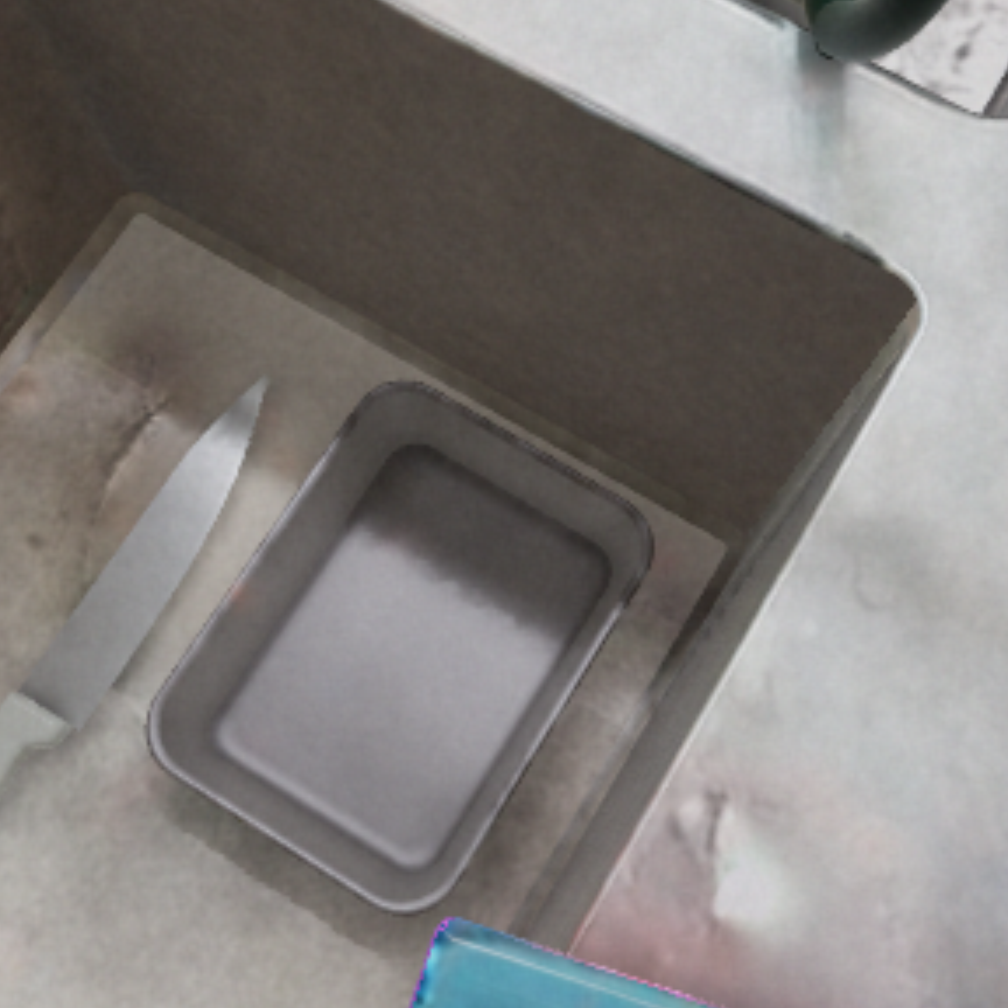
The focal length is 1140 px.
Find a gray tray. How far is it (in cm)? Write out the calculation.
Pixel: (509, 575)
Edges: (273, 842), (528, 441)
Size in pixels = sqrt((528 - 273)**2 + (842 - 441)**2) = 475 px
Actual size ~ 24.7 cm
Distance = focal length * actual size / size in pixels = 1140 * 24.7 / 475 = 59.3 cm
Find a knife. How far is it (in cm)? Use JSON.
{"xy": [68, 694], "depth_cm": 62.6}
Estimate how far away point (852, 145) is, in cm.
38.2
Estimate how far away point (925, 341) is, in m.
0.366
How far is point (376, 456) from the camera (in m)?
0.651
